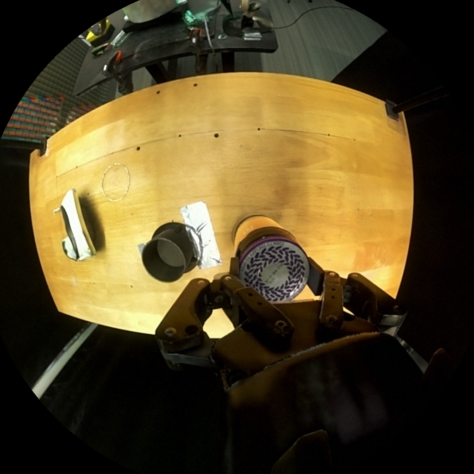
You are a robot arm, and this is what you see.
What left-right and up-down translation of the end effector aligns it with the black jar holder at 172,264, leaving depth alone? Measure in meters.
Answer: 0.163 metres to the left; 0.074 metres down
Tell me the distance from the camera to the black jar holder at 172,264. Measure in meters.
Answer: approx. 0.334 metres
